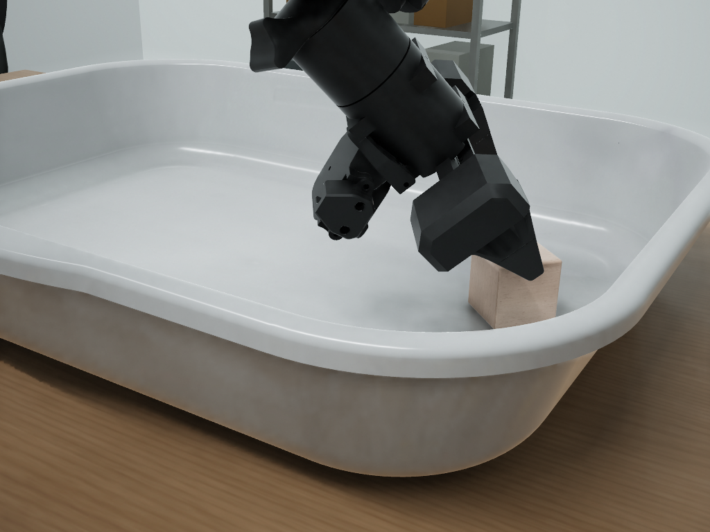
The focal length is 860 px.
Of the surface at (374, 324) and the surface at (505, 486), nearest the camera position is the surface at (505, 486).
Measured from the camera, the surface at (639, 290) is 15.4 in away.
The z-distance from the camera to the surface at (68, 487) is 16.4 in.
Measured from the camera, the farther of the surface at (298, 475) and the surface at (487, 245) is the surface at (487, 245).
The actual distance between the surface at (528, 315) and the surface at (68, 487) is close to 12.1 in.
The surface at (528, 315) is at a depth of 22.5 in.
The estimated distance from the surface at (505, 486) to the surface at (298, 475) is 4.0 in.
